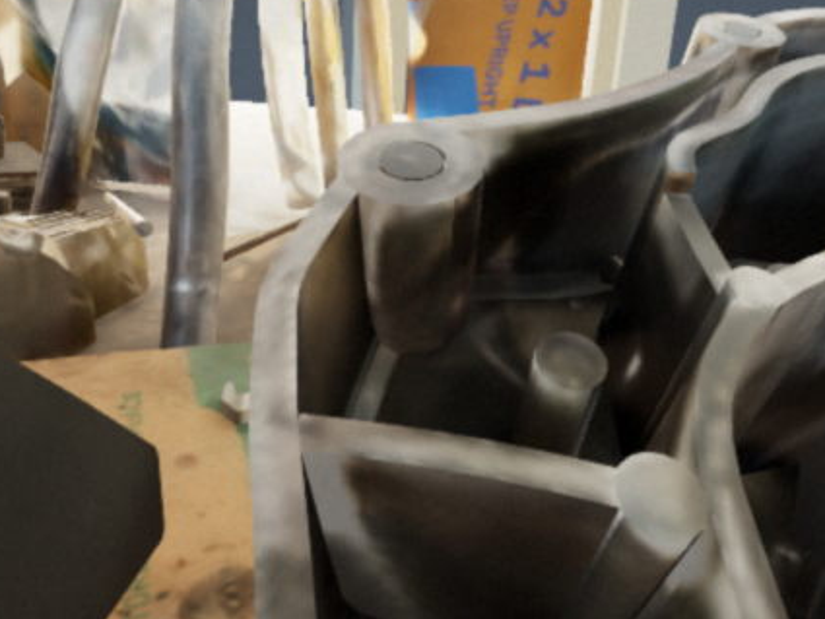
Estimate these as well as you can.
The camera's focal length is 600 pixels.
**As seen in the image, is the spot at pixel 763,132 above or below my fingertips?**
above

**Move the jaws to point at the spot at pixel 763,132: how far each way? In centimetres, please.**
right: 7.5, up: 4.3

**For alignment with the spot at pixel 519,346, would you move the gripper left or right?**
right

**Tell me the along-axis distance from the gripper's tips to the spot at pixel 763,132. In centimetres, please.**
8.5

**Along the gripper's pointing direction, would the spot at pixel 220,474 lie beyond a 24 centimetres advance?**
no

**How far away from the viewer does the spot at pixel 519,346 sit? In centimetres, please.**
13.3

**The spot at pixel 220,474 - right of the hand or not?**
no

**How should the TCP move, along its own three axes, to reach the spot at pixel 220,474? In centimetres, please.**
left: 10.7, down: 11.2, forward: 19.3

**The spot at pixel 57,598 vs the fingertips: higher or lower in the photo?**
lower

